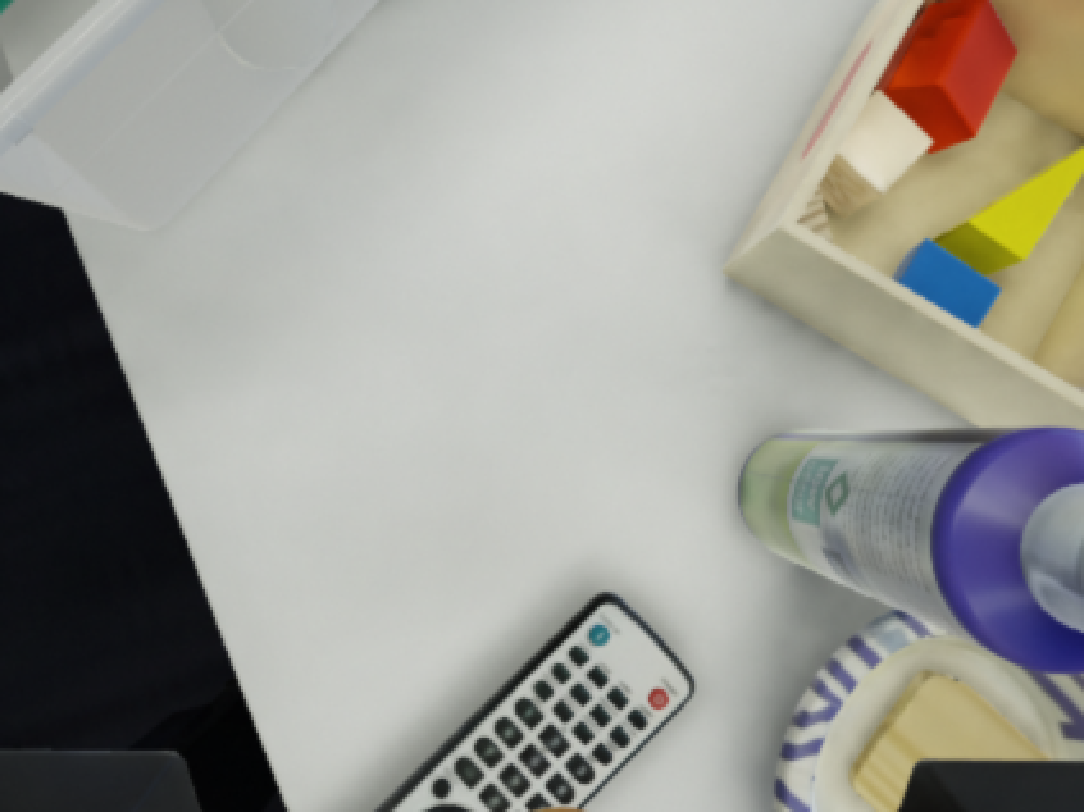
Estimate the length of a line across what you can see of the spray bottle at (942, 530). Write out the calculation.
True size: about 4.7 cm
Edges: (928, 624), (959, 428)
Size in pixels = sqrt((959 - 928)^2 + (624 - 428)^2) = 198 px
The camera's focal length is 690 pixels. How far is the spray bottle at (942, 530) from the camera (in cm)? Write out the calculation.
Distance = focal length * true size / size in pixels = 690 * 4.7 / 198 = 16.4 cm
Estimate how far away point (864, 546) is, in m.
0.17
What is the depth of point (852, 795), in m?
0.27
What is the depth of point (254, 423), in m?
0.27
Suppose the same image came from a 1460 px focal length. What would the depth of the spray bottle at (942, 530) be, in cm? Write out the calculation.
Distance = focal length * true size / size in pixels = 1460 * 4.7 / 198 = 34.7 cm
